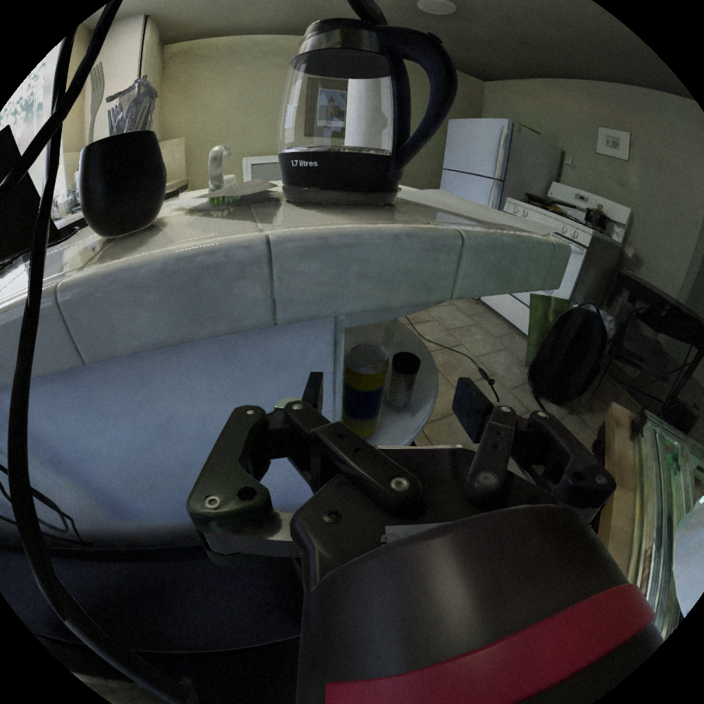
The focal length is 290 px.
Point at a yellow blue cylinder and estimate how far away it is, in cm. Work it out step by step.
Pixel: (360, 388)
Edges: (343, 385), (384, 392)
Span in pixels = √((384 - 343)² + (392 - 385)²) = 42 px
Physical span ≈ 5.5 cm
Depth = focal length × physical span / span in pixels = 290 × 5.5 / 42 = 38.0 cm
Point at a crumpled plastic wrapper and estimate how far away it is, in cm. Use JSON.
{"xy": [135, 100], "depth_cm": 16.7}
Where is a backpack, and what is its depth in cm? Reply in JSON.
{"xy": [569, 364], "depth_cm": 118.9}
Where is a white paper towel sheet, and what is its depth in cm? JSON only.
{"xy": [194, 204], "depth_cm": 32.1}
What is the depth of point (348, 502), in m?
0.073
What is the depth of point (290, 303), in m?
0.196
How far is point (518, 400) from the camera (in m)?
1.370
